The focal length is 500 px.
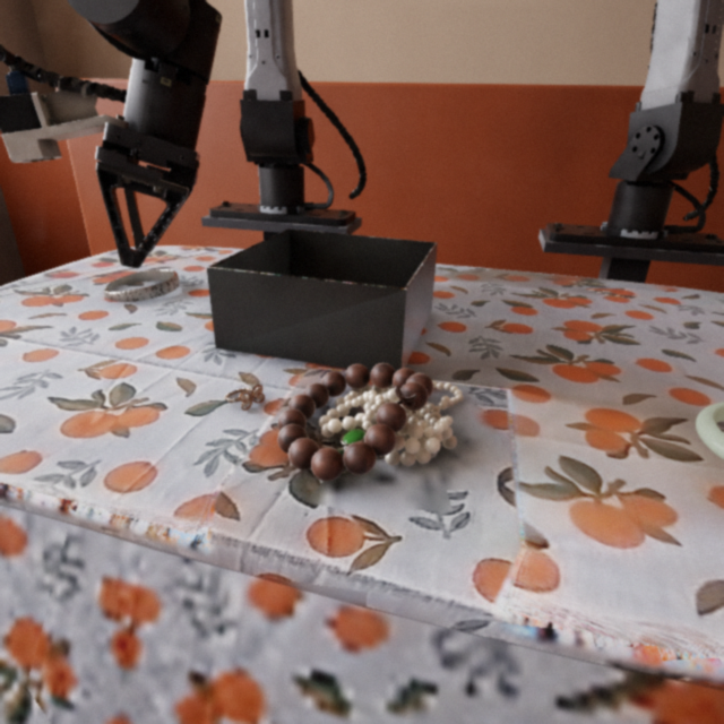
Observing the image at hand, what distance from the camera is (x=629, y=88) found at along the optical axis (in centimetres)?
77.6

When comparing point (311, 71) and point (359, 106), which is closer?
point (359, 106)

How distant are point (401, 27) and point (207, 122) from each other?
3.369 feet

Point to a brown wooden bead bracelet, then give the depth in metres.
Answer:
(333, 463), 0.216 metres

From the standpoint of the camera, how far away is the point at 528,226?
0.893 metres

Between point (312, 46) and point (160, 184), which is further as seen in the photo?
point (312, 46)

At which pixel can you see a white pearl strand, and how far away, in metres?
[425,447], 0.236 metres

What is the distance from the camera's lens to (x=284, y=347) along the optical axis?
13.09 inches

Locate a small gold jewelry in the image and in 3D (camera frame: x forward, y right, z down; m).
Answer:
(244,397), at (0.277, -0.064, 0.020)

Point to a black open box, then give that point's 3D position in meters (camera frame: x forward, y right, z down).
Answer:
(278,281), at (0.313, -0.052, -0.050)

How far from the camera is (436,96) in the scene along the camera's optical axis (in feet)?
2.758

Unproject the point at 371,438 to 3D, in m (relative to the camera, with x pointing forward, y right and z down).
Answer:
(0.223, 0.004, 0.034)

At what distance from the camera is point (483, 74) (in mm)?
1638

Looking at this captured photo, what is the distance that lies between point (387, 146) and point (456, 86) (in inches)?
5.73

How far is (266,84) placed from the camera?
60.3 cm

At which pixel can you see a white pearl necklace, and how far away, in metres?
(448,401), 0.279 metres

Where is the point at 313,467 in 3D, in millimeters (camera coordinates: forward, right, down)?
(218, -21, 46)

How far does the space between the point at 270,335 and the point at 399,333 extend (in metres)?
0.087

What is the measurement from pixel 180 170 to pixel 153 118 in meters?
0.046

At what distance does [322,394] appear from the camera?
27.4 centimetres

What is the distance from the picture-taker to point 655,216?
0.586m

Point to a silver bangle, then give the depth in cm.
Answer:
(154,276), 48.7 cm

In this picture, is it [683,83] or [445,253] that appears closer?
[683,83]
